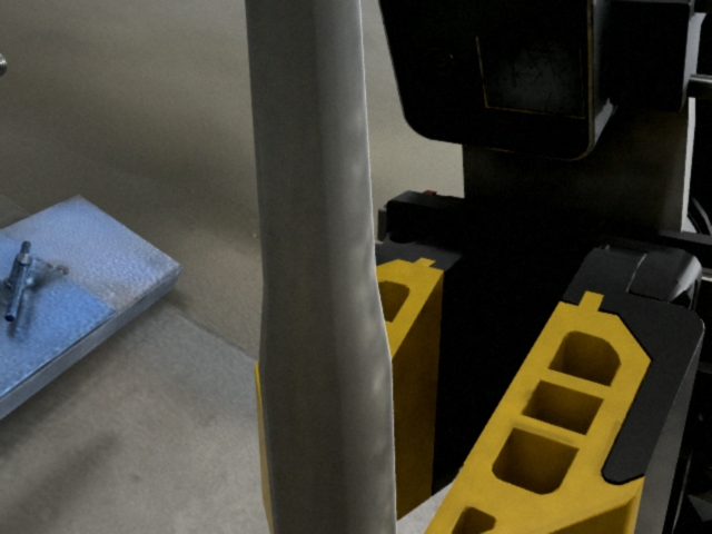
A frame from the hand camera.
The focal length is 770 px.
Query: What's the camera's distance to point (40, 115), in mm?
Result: 648 mm
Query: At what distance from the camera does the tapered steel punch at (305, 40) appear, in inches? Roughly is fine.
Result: 3 in
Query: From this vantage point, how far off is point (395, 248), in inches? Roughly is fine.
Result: 7 in
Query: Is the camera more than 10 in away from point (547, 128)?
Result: no
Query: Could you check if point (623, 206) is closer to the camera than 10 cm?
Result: no
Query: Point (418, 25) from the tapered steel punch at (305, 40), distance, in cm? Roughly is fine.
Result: 7 cm
